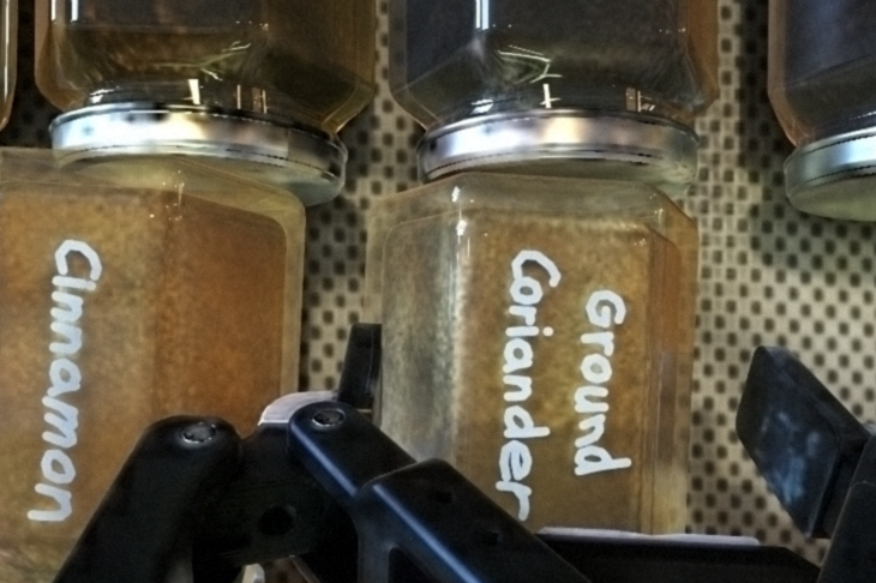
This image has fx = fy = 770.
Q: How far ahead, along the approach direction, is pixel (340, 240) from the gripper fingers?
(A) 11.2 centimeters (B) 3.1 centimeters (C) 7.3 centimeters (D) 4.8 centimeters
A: D
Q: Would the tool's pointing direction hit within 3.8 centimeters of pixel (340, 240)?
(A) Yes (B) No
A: B
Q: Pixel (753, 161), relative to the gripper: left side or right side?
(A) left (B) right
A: B
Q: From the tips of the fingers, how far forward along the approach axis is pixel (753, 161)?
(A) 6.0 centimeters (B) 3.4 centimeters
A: A
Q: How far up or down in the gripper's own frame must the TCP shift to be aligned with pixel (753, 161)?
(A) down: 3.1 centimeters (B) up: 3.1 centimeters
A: B
